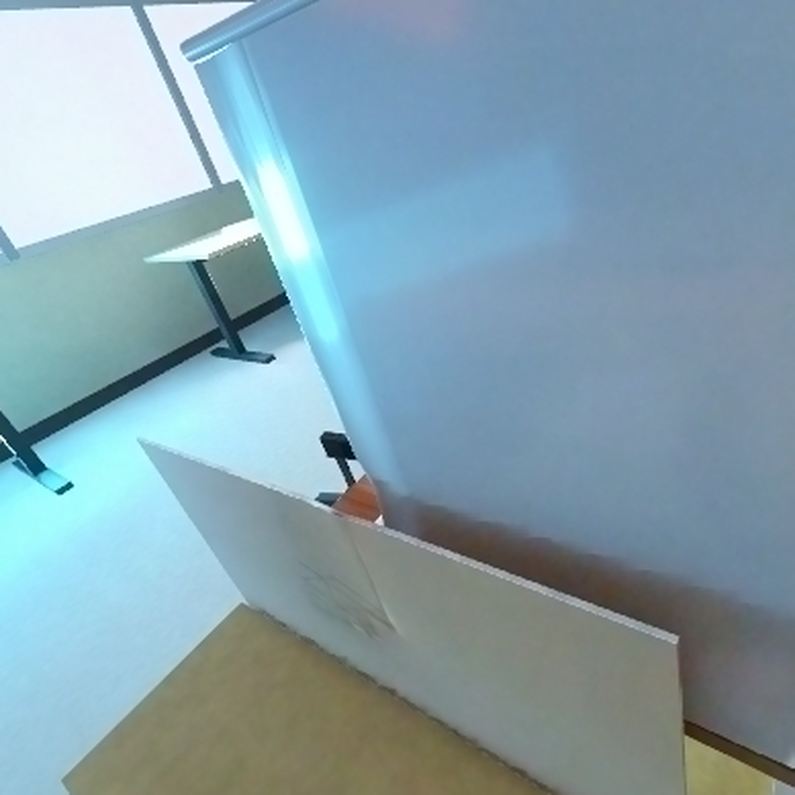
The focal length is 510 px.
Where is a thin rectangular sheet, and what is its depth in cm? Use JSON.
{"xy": [603, 708], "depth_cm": 34.1}
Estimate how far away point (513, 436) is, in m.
0.300
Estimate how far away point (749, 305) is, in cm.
19.3
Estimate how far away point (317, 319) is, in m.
0.357
